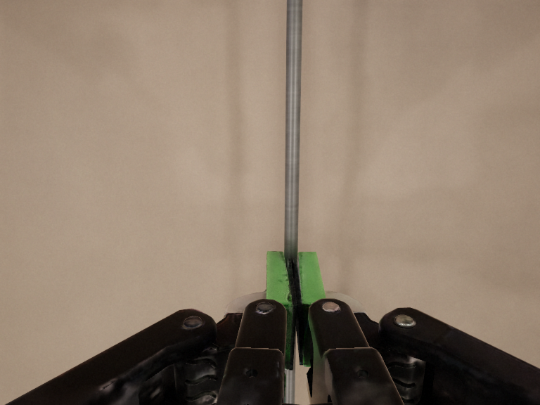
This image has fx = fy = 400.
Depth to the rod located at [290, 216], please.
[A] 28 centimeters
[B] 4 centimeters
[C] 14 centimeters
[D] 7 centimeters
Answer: [C]
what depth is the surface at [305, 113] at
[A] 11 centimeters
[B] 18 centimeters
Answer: [B]
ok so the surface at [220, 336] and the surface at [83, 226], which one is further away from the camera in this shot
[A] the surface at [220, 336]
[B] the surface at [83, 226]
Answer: [B]
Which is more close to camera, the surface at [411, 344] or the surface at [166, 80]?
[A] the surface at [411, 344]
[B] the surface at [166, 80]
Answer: [A]
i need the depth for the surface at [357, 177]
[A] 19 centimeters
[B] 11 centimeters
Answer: [A]
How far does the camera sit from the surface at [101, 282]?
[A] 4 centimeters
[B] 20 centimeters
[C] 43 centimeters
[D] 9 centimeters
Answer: [B]
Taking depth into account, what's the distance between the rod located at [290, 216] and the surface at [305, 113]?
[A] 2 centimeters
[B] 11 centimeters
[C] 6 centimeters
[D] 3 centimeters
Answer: [C]
